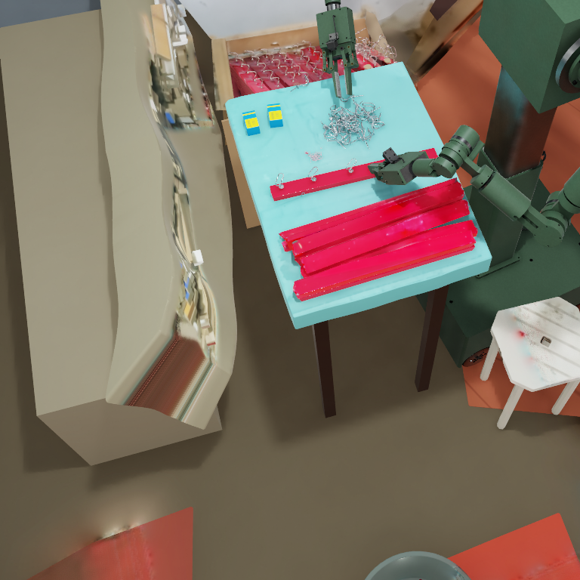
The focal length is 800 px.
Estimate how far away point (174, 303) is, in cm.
205.7
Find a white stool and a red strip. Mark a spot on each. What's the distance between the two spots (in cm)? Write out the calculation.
White stool: at (516, 337), depth: about 251.7 cm
Red strip: at (327, 236), depth: about 198.2 cm
Gap in the image plane: about 62.5 cm
Depth gap = 251.7 - 198.2 = 53.5 cm
Distance = sqrt(gap in the image plane^2 + depth gap^2) = sqrt(62.5^2 + 53.5^2) = 82.3 cm
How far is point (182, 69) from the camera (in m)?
2.981
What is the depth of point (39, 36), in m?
2.995
